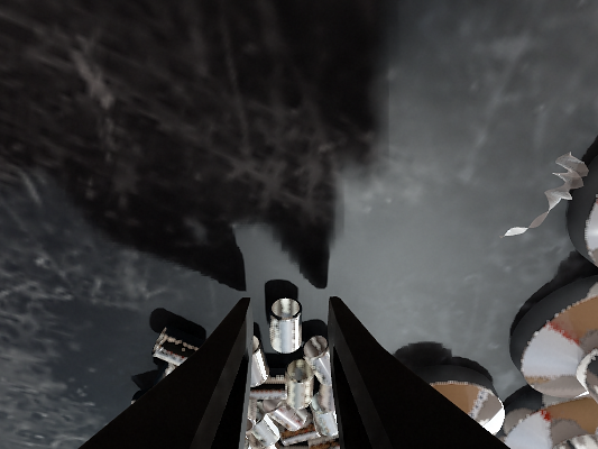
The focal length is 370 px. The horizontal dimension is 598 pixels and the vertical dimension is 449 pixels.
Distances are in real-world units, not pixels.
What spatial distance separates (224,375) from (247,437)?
0.309ft

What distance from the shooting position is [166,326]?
0.129 m

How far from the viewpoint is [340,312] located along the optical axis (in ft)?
0.328

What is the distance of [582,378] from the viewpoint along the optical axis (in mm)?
127

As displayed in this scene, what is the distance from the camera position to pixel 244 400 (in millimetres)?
98

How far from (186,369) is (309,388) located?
7.7 cm

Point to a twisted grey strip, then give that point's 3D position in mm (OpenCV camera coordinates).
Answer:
[575, 163], at (75, -16, 101)

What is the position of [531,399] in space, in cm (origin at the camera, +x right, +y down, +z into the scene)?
(9.7, 7.3, 15.5)

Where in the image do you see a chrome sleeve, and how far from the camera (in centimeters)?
(285, 319), 11.8 centimeters

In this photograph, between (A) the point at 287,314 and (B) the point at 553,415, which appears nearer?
(A) the point at 287,314

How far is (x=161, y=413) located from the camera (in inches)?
2.33

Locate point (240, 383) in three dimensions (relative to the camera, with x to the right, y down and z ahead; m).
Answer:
(-0.016, 0.043, 0.100)

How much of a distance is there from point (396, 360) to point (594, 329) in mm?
91

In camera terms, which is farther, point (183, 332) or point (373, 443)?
point (183, 332)

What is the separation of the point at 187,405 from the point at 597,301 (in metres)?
0.130

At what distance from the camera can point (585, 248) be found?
0.113m

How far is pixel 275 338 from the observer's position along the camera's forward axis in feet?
0.404

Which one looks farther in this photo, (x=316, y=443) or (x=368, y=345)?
(x=316, y=443)

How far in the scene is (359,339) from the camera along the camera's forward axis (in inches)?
3.32
